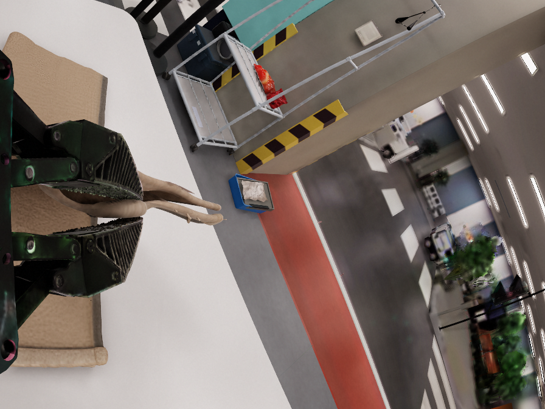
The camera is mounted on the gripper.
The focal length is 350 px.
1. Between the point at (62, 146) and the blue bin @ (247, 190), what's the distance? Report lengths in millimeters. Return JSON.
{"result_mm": 2031}
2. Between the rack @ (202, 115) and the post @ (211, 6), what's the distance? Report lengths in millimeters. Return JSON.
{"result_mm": 669}
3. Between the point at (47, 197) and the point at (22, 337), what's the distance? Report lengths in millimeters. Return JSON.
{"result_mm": 150}
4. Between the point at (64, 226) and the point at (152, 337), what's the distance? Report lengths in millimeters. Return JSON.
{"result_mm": 161}
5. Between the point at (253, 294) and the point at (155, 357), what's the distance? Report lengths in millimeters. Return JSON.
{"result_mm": 1561}
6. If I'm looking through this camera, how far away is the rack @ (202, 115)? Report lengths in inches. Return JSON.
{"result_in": 81.7}
